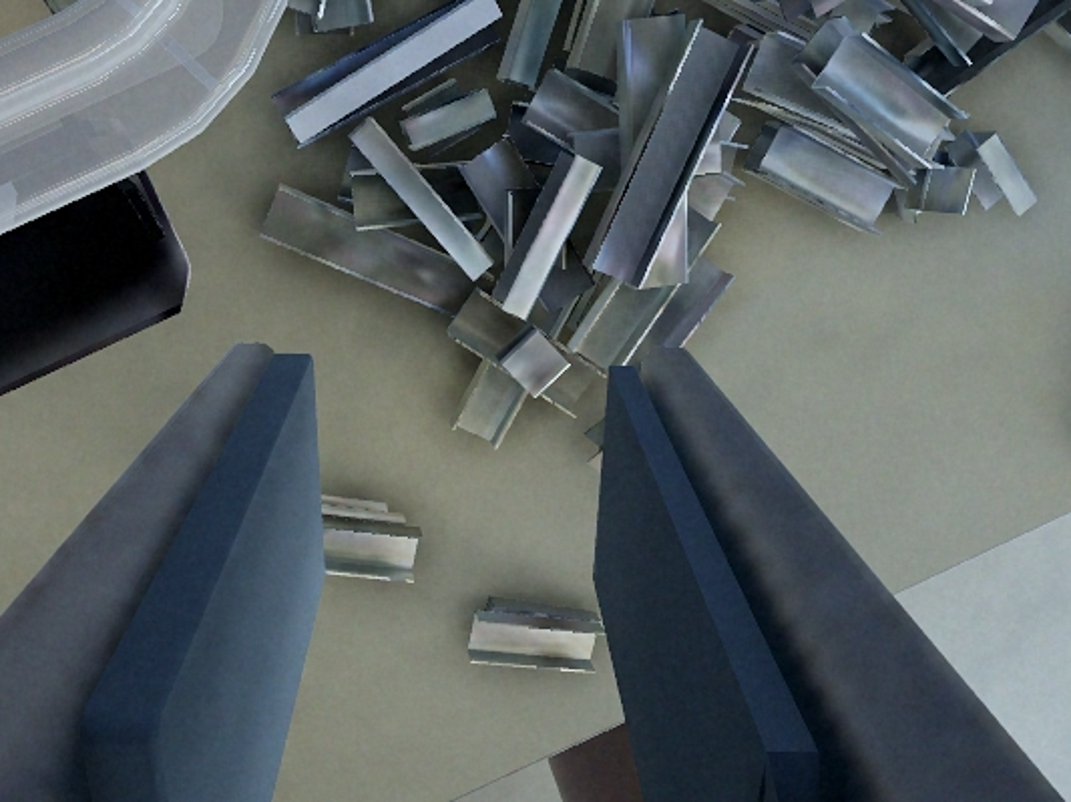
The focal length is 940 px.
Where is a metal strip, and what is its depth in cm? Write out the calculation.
Pixel: (664, 185)
Opposite edges: (613, 277), (720, 36)
Span in the image = sqrt((720 - 613)^2 + (277 - 36)^2) = 264 px
Physical span: about 5.3 cm
Depth = focal length * physical span / span in the image = 940 * 5.3 / 264 = 18.9 cm
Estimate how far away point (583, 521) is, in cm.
25.7
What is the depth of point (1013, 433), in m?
0.267
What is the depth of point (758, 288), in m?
0.242
